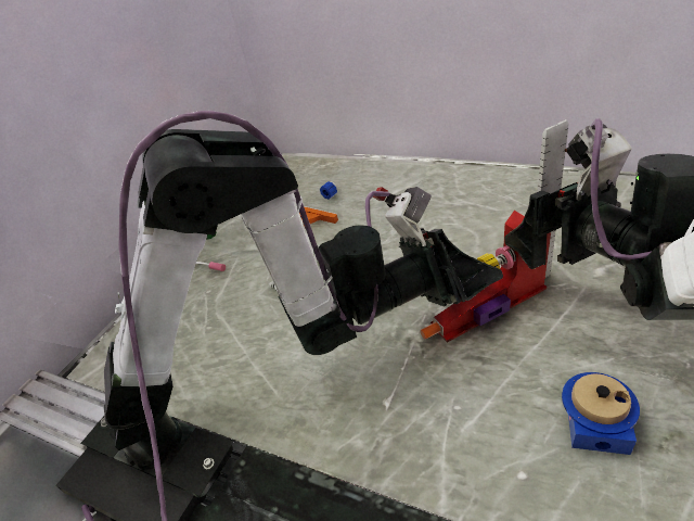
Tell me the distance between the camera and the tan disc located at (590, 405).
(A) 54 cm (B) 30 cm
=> A
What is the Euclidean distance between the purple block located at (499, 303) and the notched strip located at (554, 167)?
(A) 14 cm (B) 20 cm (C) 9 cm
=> B
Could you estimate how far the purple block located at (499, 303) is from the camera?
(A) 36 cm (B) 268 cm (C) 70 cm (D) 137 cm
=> C
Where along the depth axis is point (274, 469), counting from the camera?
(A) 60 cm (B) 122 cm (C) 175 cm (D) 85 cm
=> A
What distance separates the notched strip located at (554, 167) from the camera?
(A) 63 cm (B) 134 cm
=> A
